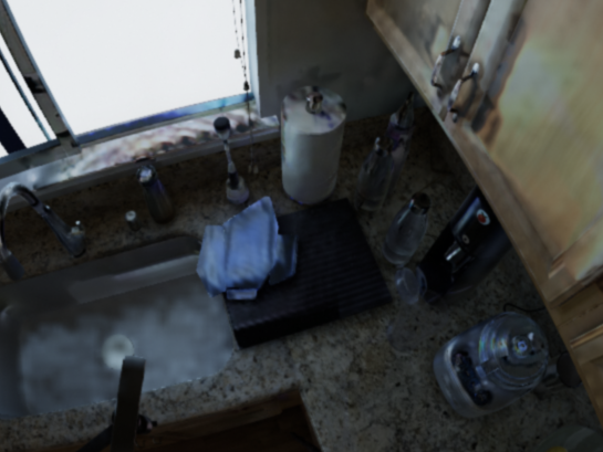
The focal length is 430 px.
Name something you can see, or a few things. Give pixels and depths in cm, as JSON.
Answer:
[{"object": "black ribbed drying mat", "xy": [324, 275], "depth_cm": 107.7}, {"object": "paper towel roll", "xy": [303, 109], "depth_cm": 96.0}, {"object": "food processor", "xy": [494, 371], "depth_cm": 82.0}, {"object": "clear bottle", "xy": [413, 233], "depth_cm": 93.4}]

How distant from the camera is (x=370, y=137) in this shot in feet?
4.171

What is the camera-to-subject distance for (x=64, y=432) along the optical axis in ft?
2.864

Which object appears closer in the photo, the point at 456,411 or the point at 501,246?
the point at 501,246

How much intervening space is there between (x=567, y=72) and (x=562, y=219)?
0.603 feet

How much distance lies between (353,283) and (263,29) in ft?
2.083

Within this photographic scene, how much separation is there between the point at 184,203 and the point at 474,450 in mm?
995

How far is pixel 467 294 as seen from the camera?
1040 mm

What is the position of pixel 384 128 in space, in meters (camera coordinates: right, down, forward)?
(0.247, -0.290, 1.254)

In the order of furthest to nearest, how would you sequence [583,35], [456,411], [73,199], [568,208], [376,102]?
[376,102]
[73,199]
[456,411]
[568,208]
[583,35]

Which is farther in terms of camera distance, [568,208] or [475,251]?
[475,251]

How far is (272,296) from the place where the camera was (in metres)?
1.050

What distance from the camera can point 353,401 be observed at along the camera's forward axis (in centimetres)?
94.2

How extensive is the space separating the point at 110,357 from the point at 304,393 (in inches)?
25.26

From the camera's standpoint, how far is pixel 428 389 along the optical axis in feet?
3.130

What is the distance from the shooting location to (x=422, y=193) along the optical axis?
34.95 inches

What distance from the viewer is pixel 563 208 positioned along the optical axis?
0.466 meters

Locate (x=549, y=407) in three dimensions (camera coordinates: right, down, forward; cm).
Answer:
(62.5, 47.4, 91.7)
